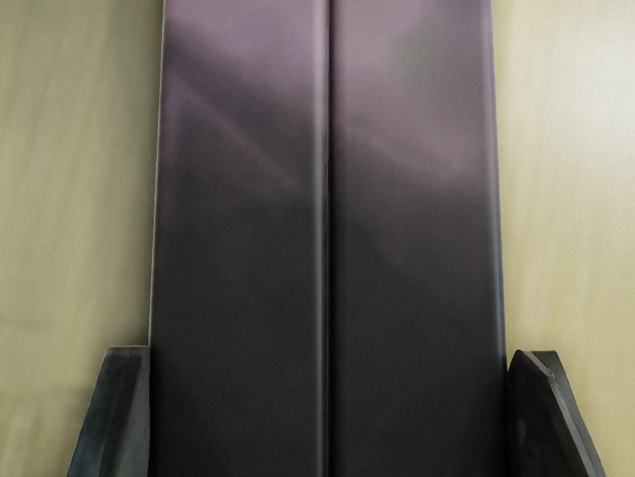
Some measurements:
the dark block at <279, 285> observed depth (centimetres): 12
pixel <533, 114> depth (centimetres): 14
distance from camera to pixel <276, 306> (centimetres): 12
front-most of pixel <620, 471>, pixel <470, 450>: pixel <470, 450>
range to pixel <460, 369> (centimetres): 12
